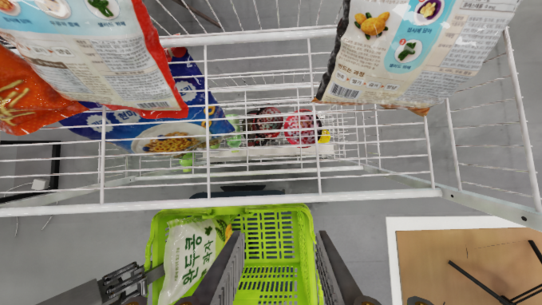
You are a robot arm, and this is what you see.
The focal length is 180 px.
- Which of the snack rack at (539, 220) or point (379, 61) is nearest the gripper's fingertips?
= point (379, 61)
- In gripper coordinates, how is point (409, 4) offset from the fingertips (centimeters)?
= right by 10.6, up by 18.6, forward by 1.5
